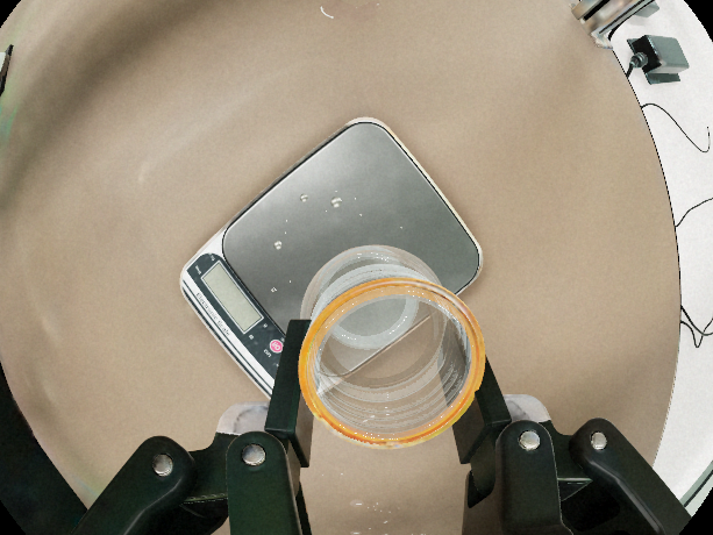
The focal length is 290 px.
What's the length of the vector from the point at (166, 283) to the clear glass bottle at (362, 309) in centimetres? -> 18.8 centimeters
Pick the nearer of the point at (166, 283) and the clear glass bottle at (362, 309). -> the clear glass bottle at (362, 309)
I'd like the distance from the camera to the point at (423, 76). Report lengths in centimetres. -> 20.5 centimeters
